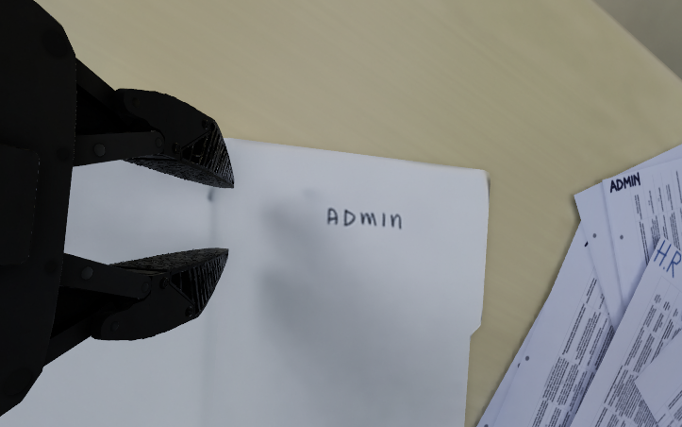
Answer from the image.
The z-distance from the camera to the sheet seen at column 654, row 305 is 31.4 cm.
Measured from the camera, pixel column 590, row 296 is 30.7 cm away.
Relative to the camera, pixel column 588, row 275 sits at a depth of 30.6 cm.
Pixel column 306, row 366 is farther from the camera than pixel column 57, row 325 by 15.6 cm.
The vector from the sheet seen at column 654, row 305 to pixel column 572, row 396 has a length of 12.5 cm.
